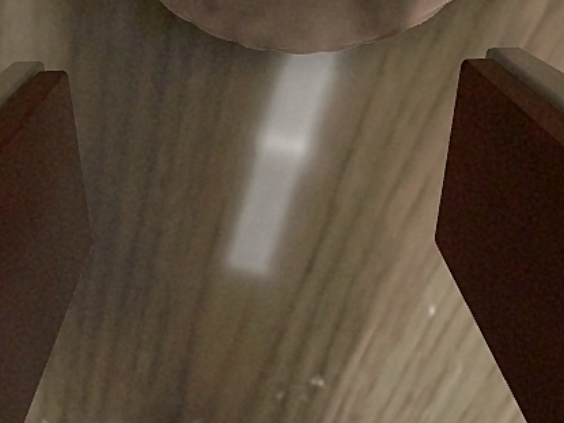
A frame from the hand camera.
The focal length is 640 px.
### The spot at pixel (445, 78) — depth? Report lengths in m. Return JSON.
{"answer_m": 0.128}

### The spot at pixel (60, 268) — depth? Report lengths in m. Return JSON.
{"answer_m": 0.066}

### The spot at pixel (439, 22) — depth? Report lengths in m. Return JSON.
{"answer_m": 0.122}

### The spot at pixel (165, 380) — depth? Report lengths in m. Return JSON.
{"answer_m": 0.161}

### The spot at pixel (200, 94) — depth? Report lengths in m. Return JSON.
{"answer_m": 0.126}

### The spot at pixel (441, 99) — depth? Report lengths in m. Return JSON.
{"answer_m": 0.130}

